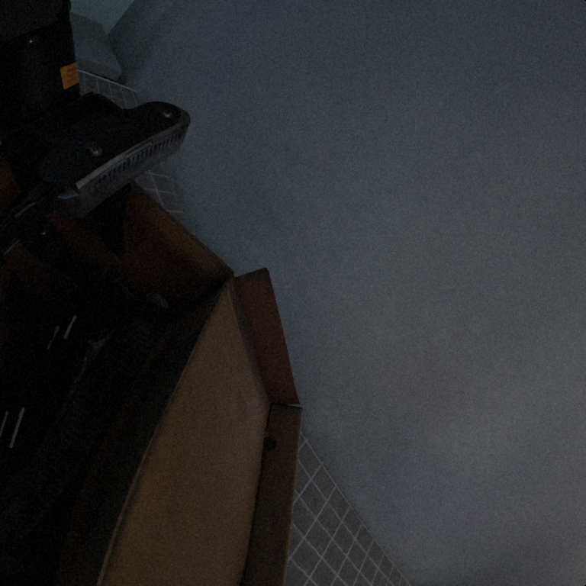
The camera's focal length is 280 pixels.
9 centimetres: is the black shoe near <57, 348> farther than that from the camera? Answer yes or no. yes
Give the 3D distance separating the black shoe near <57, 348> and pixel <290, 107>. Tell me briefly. The distance is about 44.0 centimetres.
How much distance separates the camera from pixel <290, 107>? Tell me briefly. I'd estimate 38.7 centimetres.
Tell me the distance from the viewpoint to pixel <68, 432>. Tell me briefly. Somewhere near 10.2 centimetres.
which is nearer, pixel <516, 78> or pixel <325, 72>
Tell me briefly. Looks like pixel <516, 78>.
